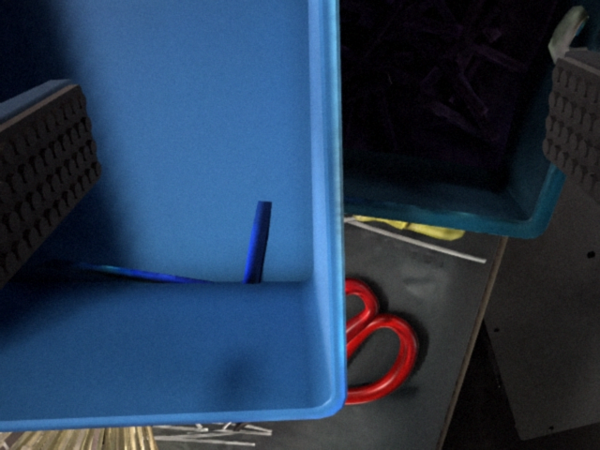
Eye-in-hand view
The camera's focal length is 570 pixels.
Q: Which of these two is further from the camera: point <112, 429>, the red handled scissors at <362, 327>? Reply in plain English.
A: Of point <112, 429> and the red handled scissors at <362, 327>, the one with the larger depth is the red handled scissors at <362, 327>.
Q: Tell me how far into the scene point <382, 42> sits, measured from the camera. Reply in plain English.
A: Measured from the camera, point <382, 42> is 0.272 m away.
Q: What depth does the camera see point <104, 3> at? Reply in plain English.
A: Relative to the camera, point <104, 3> sits at a depth of 0.177 m.
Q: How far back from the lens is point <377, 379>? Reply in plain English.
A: The range from the camera to point <377, 379> is 0.452 m.
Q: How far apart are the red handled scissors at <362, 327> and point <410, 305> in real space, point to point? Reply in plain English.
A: The Euclidean distance from the red handled scissors at <362, 327> to point <410, 305> measures 0.040 m.
